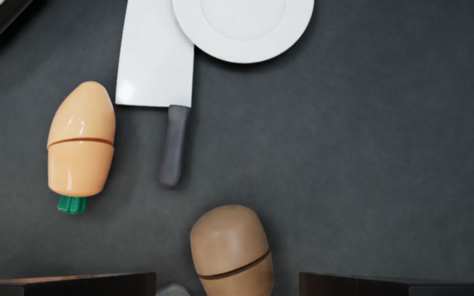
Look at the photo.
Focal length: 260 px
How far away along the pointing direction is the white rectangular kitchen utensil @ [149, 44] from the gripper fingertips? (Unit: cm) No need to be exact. 5 cm.
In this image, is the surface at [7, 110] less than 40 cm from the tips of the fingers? Yes.
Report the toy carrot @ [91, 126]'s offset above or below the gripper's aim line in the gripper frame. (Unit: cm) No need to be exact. 8 cm up.
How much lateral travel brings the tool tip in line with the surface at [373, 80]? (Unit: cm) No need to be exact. 10 cm to the right.
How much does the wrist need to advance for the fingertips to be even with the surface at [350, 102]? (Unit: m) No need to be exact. 0.06 m.
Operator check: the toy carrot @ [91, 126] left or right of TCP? Left.
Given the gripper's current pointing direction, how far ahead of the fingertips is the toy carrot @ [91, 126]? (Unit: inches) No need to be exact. 1 in.
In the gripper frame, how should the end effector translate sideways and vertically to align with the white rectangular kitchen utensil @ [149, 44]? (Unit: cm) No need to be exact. 6 cm to the left, 14 cm up.
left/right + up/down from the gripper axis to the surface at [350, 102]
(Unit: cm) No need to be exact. 9 cm to the right, 10 cm up.
